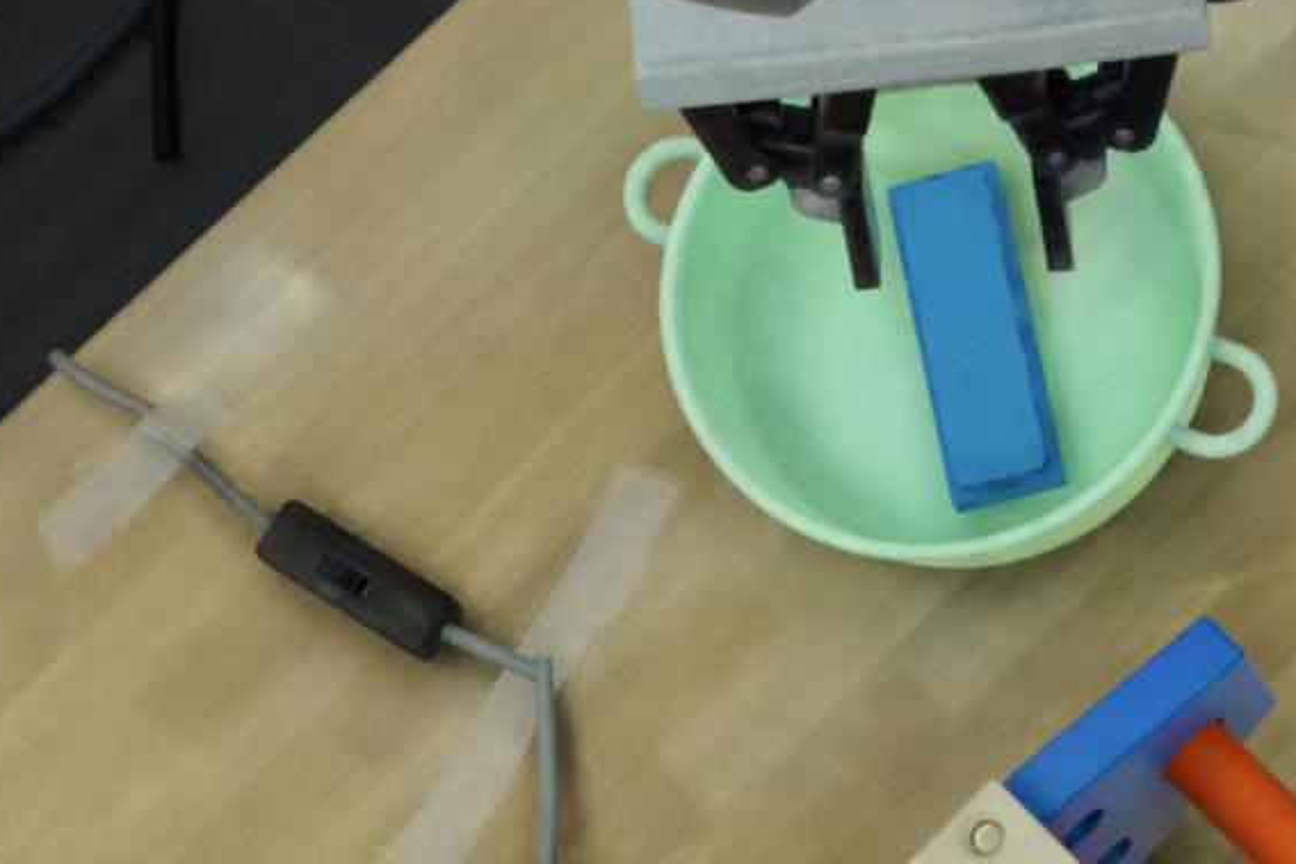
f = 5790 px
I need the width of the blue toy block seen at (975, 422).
about 0.03 metres

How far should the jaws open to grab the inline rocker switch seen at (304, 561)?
about 0.02 metres

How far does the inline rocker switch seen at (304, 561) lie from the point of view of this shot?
about 1.63 metres

